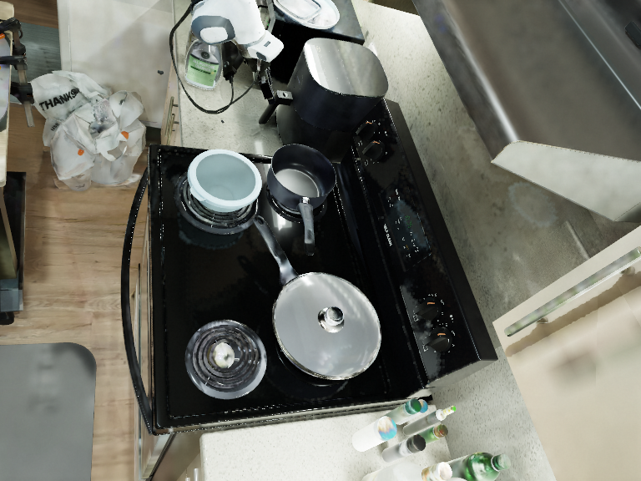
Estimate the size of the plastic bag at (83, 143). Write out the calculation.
Actual span ≈ 40.1 cm
Edges: (50, 151), (145, 131)
Span in pixels = √((145 - 50)² + (151 - 131)²) = 97 px
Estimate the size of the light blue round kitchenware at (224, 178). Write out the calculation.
Actual span ≈ 18.4 cm
Edges: (189, 167), (260, 190)
Span in pixels = √((260 - 189)² + (190 - 167)²) = 75 px
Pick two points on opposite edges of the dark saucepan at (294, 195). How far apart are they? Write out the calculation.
Actual span ≈ 15.4 cm
Edges: (268, 188), (321, 204)
Span in pixels = √((321 - 268)² + (204 - 188)²) = 55 px
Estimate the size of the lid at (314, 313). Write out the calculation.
Actual span ≈ 27.1 cm
Edges: (285, 284), (368, 367)
Span in pixels = √((368 - 285)² + (367 - 284)²) = 117 px
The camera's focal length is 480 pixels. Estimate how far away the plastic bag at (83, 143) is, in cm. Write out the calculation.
Distance from the camera = focal length × actual span / span in pixels = 480 × 40.1 / 97 = 198.4 cm
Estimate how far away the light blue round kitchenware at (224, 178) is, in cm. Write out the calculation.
Distance from the camera = focal length × actual span / span in pixels = 480 × 18.4 / 75 = 117.8 cm
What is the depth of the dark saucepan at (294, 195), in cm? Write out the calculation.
Distance from the camera = focal length × actual span / span in pixels = 480 × 15.4 / 55 = 134.4 cm
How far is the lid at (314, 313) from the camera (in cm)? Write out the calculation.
Distance from the camera = focal length × actual span / span in pixels = 480 × 27.1 / 117 = 111.2 cm
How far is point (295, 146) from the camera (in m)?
1.40
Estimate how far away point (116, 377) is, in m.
1.83
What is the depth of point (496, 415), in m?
1.07
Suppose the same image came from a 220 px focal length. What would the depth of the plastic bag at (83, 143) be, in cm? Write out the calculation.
Distance from the camera = focal length × actual span / span in pixels = 220 × 40.1 / 97 = 90.9 cm
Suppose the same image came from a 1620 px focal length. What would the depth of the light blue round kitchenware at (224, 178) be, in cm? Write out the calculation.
Distance from the camera = focal length × actual span / span in pixels = 1620 × 18.4 / 75 = 397.4 cm
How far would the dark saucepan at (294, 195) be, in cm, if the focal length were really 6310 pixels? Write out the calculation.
Distance from the camera = focal length × actual span / span in pixels = 6310 × 15.4 / 55 = 1766.8 cm
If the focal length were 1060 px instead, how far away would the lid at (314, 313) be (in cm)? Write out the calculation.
Distance from the camera = focal length × actual span / span in pixels = 1060 × 27.1 / 117 = 245.5 cm
